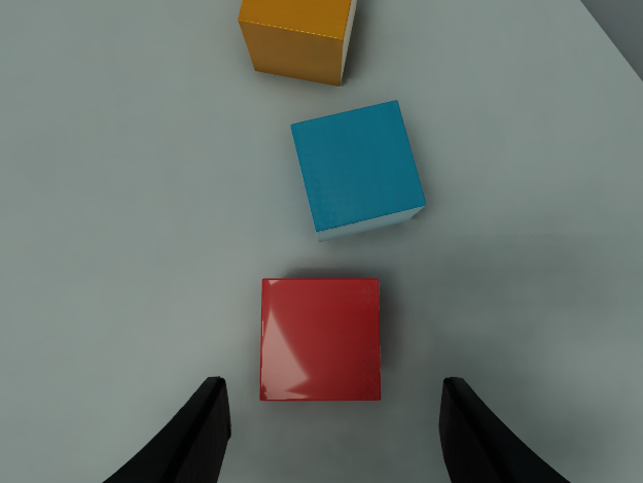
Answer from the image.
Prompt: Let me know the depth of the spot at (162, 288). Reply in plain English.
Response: Its depth is about 191 mm.

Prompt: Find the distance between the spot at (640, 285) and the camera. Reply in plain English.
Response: That's 189 mm.

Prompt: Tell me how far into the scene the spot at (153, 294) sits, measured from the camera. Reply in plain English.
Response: It's about 191 mm away.

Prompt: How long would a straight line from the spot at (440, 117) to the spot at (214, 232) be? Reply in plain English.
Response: 111 mm

